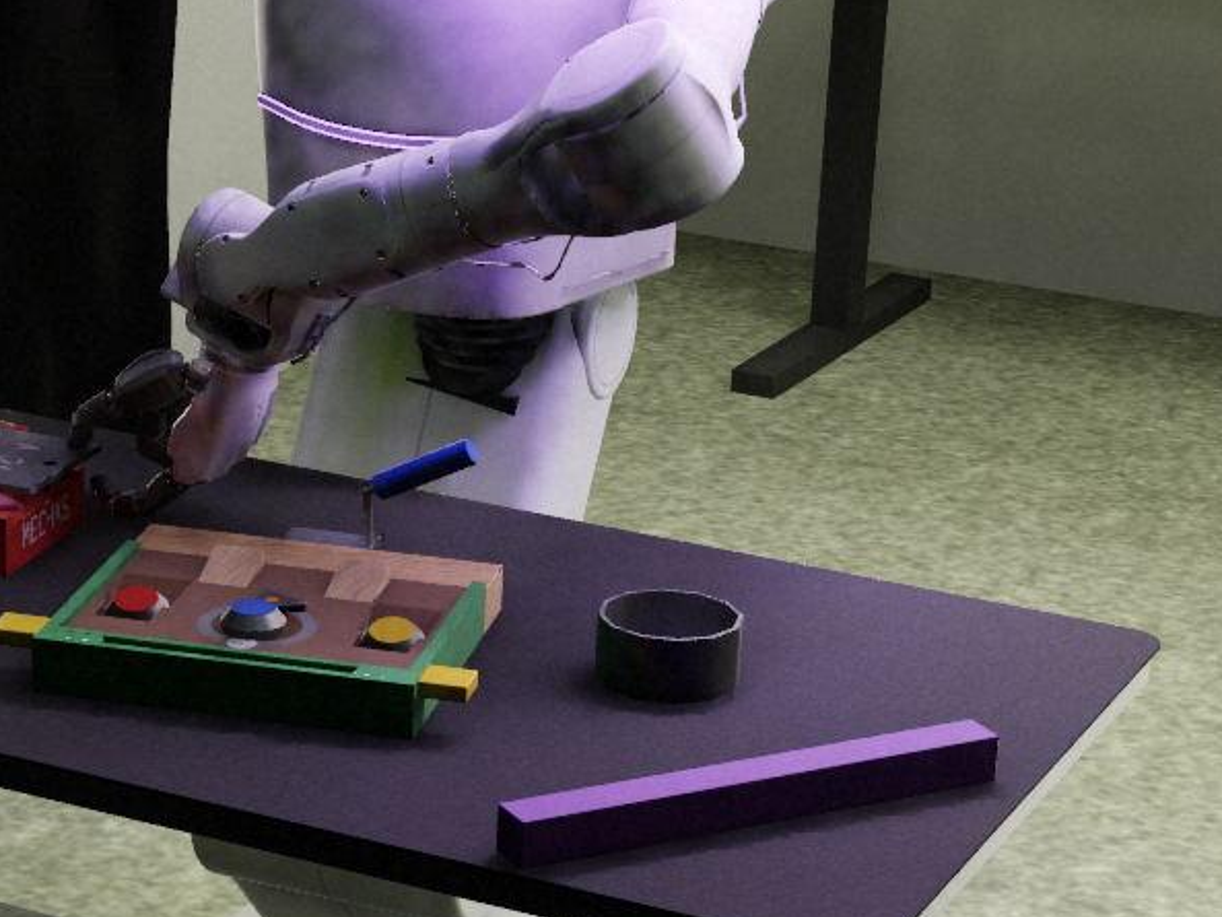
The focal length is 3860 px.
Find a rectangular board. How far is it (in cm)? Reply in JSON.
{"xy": [102, 668], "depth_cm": 254.6}
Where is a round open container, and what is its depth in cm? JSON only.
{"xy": [687, 668], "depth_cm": 258.3}
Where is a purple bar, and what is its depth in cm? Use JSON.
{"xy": [862, 782], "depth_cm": 243.6}
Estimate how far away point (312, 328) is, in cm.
277.9
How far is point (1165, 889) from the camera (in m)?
4.160
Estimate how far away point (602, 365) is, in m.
3.104
